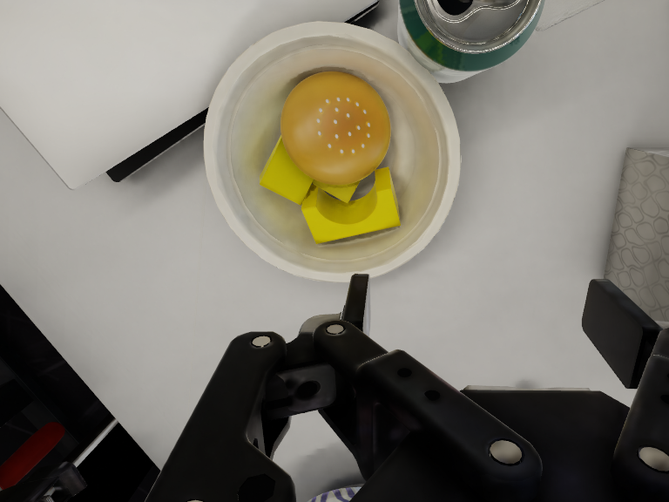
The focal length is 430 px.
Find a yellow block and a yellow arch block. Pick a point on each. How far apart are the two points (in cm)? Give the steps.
Yellow block: pixel (277, 180), depth ≈ 27.6 cm
Yellow arch block: pixel (321, 206), depth ≈ 28.6 cm
Difference in the image plane ≈ 3.1 cm
Depth difference = 28.6 − 27.6 = 1.0 cm
Distance = √(difference in the image plane² + depth difference²) = √(3.1² + 1.0²) = 3.3 cm
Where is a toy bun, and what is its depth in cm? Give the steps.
Pixel: (348, 133)
Edges: (335, 70), (335, 184)
Size in the image = 184 − 70 = 114 px
Physical size ≈ 7.2 cm
Distance = focal length × physical size / size in the image = 430 × 7.2 / 114 = 27.2 cm
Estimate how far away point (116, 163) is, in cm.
25.9
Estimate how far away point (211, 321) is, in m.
0.357
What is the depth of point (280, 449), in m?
0.399
